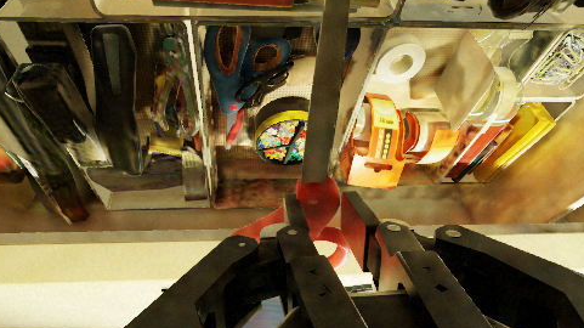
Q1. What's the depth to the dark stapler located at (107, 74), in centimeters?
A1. 30.3 cm

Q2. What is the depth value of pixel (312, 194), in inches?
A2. 6.0 in

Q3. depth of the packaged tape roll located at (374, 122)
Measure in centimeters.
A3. 38.0 cm

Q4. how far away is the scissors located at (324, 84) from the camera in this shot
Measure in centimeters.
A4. 10.5 cm

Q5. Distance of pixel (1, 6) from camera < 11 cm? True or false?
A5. false

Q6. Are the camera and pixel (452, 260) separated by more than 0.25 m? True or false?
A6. false

